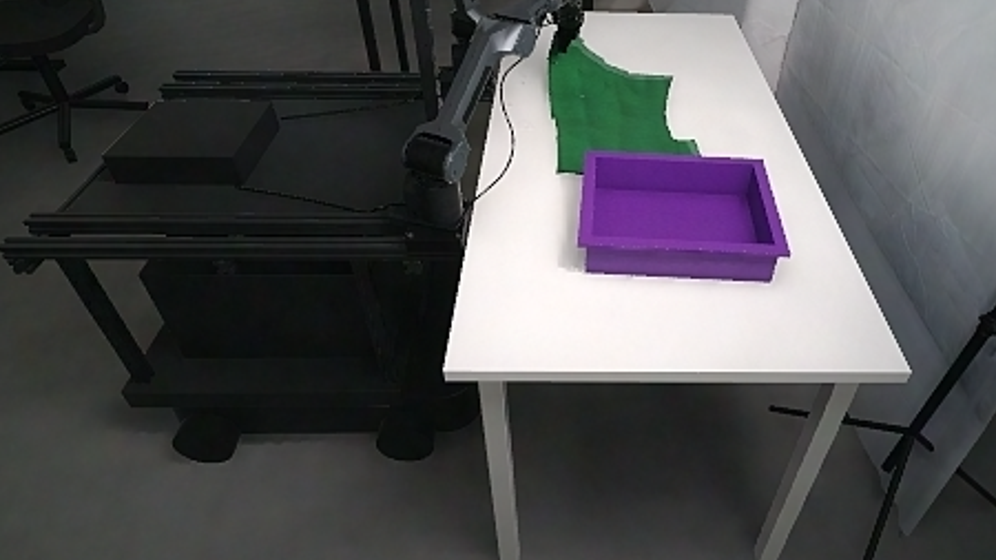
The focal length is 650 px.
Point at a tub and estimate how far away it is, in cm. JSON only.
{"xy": [651, 195], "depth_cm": 130.3}
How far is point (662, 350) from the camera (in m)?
1.003
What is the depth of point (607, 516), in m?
1.567
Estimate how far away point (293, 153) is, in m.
1.447
